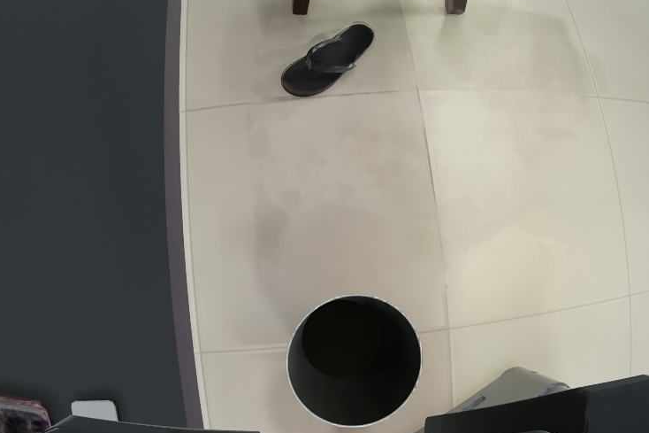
Q1. Grasp planning: width of the dark round bin? Tell me briefly.
A1. The breadth of the dark round bin is about 24.4 cm.

